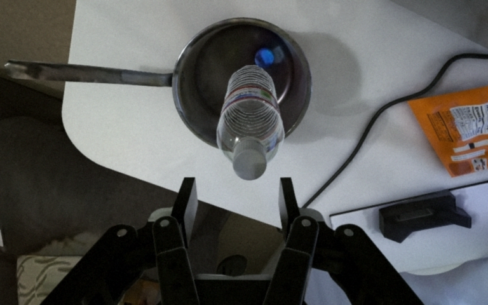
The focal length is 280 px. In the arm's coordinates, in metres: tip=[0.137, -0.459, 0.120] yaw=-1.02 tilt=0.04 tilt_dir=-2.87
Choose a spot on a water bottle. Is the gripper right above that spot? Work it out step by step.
Water bottle: pixel (252, 105)
Spot straight below the gripper: (238, 157)
Gap right in the picture ≈ 0.010 m
Gap up in the picture ≈ 0.024 m
Picture right, in the arm's axes = (cos(yaw), sin(yaw)) = (cos(-1.02), sin(-1.02)) = (0.523, -0.852)
Picture up, in the arm's axes = (-sin(yaw), cos(yaw)) = (0.852, 0.523)
Move = gap right × picture right + gap up × picture up = 0.010 × (0.523, -0.852) + 0.024 × (0.852, 0.523) = (0.026, 0.004) m
Target = tip + move = (0.137, -0.459) + (0.026, 0.004) = (0.163, -0.455) m
Length of the move = √(0.026² + 0.004²) = 0.026 m
Lined up (within 0.02 m)? 0.026 ≥ 0.02, so no
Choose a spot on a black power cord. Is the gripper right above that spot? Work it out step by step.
Black power cord: pixel (371, 124)
Spot straight below the gripper: (238, 157)
Gap right in the picture ≈ 0.190 m
Gap up in the picture ≈ -0.061 m (measured in the arm's xy plane; from this camera angle, the point appears above the landing spot)
Picture right, in the arm's axes = (cos(yaw), sin(yaw)) = (cos(-1.02), sin(-1.02)) = (0.523, -0.852)
Picture up, in the arm's axes = (-sin(yaw), cos(yaw)) = (0.852, 0.523)
Move = gap right × picture right + gap up × picture up = 0.190 × (0.523, -0.852) + (-0.061) × (0.852, 0.523) = (0.047, -0.194) m
Target = tip + move = (0.137, -0.459) + (0.047, -0.194) = (0.184, -0.653) m
Length of the move = √(0.047² + (-0.194)²) = 0.200 m
Lined up (within 0.02 m)? 0.200 ≥ 0.02, so no
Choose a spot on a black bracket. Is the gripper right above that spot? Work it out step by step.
Black bracket: pixel (399, 225)
Spot straight below the gripper: (238, 157)
Gap right in the picture ≈ 0.273 m
Gap up in the picture ≈ -0.243 m
Picture right, in the arm's axes = (cos(yaw), sin(yaw)) = (cos(-1.02), sin(-1.02)) = (0.523, -0.852)
Picture up, in the arm's axes = (-sin(yaw), cos(yaw)) = (0.852, 0.523)
Move = gap right × picture right + gap up × picture up = 0.273 × (0.523, -0.852) + (-0.243) × (0.852, 0.523) = (-0.064, -0.360) m
Target = tip + move = (0.137, -0.459) + (-0.064, -0.360) = (0.073, -0.819) m
Length of the move = √((-0.064)² + (-0.360)²) = 0.366 m
Lined up (within 0.02 m)? 0.366 ≥ 0.02, so no
